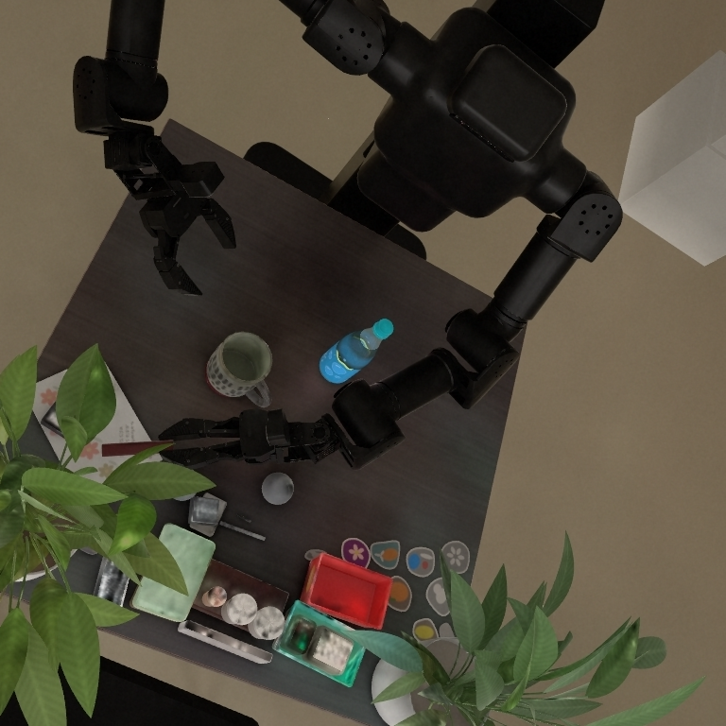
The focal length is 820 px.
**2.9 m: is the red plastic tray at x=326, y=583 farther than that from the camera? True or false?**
False

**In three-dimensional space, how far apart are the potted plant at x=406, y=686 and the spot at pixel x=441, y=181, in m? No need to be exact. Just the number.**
0.8

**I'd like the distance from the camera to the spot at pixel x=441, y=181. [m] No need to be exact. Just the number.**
1.4

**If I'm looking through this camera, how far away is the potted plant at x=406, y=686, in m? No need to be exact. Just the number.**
1.3

